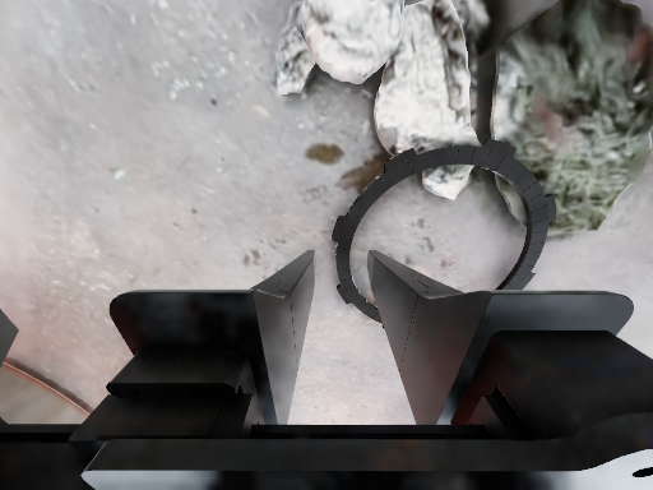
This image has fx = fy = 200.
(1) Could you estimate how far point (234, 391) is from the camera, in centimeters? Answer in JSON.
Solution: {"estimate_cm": 3.8}
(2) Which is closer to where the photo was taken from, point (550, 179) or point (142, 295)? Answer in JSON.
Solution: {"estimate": "point (142, 295)"}
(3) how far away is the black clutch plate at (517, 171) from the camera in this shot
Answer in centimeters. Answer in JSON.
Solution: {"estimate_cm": 9.5}
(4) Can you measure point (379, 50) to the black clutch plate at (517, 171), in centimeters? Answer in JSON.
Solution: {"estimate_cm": 8.3}
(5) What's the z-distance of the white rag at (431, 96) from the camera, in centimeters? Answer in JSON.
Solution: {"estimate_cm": 8.7}
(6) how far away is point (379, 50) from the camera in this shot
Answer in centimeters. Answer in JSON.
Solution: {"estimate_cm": 7.8}
